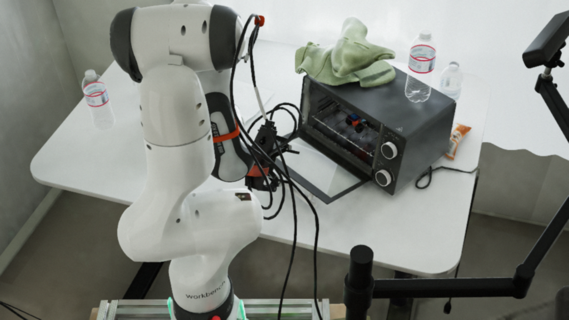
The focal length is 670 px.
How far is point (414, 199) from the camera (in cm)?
174.3
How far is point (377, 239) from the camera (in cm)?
165.6
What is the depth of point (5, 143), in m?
2.485
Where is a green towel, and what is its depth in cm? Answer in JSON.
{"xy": [347, 55], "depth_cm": 169.5}
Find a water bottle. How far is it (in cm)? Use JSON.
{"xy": [91, 88], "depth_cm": 185.9}
